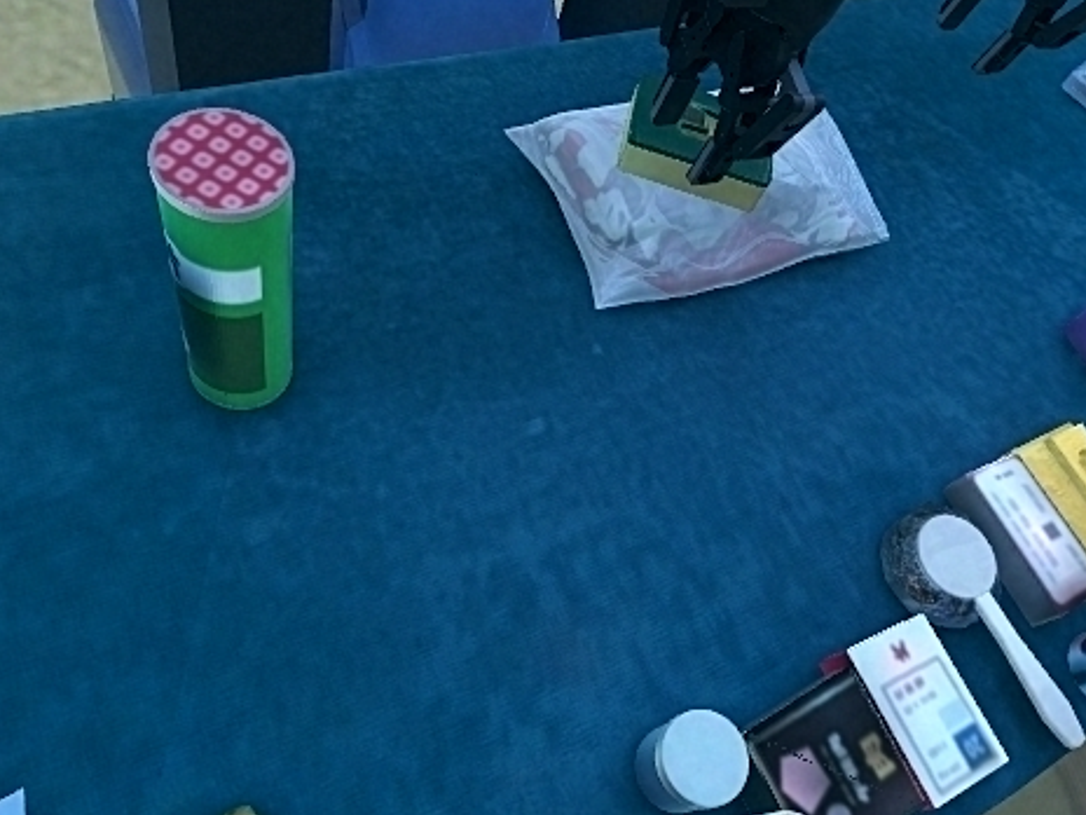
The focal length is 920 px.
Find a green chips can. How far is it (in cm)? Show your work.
Pixel: (249, 305)
Endpoints: (177, 299), (292, 299)
Size in the image = 292 - 177 = 115 px
True size: about 6.1 cm
Distance from the camera = focal length * true size / size in the image = 920 * 6.1 / 115 = 48.8 cm
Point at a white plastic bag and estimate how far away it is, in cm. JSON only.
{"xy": [649, 244], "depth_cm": 69.2}
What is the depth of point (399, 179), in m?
0.714
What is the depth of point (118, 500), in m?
0.551
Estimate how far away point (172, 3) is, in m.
0.753
